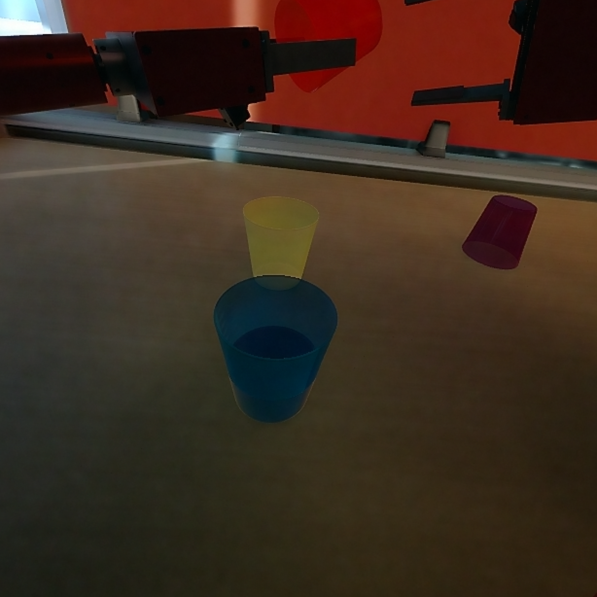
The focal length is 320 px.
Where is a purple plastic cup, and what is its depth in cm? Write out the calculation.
Location: (503, 215)
Opposite edges: (486, 265), (511, 196)
Apparent size = √((511 - 486)² + (265 - 196)²) = 73 px
True size ≈ 10.0 cm
Distance from the camera = focal length · true size / apparent size = 320 · 10.0 / 73 = 43.8 cm
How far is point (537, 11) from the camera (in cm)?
27.1
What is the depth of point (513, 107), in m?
0.337
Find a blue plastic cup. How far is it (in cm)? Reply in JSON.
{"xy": [272, 376], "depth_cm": 18.1}
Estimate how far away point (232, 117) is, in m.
0.285
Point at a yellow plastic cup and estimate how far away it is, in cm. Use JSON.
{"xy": [265, 218], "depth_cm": 36.3}
